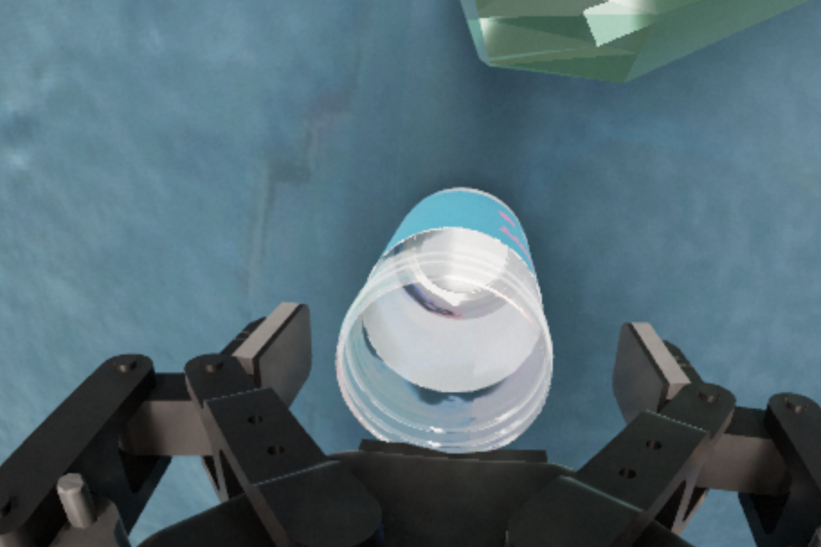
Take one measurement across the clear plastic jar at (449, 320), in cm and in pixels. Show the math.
Actual span ≈ 4.9 cm
Opposite edges: (343, 320), (547, 320)
Apparent span = 547 − 343 = 204 px
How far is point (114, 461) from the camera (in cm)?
7.6
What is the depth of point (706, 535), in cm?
26.2
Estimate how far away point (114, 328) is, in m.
0.253
